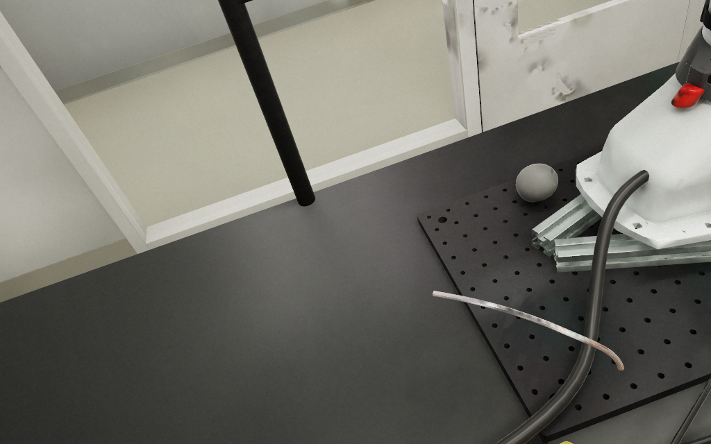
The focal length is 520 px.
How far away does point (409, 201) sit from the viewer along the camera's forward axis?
689 millimetres

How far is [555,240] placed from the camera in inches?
21.20

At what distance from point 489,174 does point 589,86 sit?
1.724 meters

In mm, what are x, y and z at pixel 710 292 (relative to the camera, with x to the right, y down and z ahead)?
(332, 66, 482)

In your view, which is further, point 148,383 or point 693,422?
point 148,383

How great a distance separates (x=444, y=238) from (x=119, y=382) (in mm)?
403

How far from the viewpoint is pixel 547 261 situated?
0.551 metres

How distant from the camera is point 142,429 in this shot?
527mm

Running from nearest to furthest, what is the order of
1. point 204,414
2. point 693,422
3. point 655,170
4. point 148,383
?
point 693,422 → point 655,170 → point 204,414 → point 148,383

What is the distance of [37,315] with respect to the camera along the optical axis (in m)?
0.691

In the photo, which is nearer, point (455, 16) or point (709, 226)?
point (709, 226)

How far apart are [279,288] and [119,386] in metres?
0.206

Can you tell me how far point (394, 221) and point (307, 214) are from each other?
0.417ft

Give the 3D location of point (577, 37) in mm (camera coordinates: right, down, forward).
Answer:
(852, -711, 1980)

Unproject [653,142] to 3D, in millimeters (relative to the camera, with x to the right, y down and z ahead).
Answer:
(273, -73, 473)

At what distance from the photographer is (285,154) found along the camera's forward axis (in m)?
0.671

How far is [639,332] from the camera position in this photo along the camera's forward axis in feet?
1.539

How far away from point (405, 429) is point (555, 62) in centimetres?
190.8

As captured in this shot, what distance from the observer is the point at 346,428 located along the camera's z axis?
0.478 metres

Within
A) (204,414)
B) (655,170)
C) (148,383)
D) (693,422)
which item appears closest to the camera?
(693,422)

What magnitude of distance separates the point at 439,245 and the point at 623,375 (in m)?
0.231

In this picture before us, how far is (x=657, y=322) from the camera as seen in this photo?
0.472 metres

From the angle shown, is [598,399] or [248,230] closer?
[598,399]
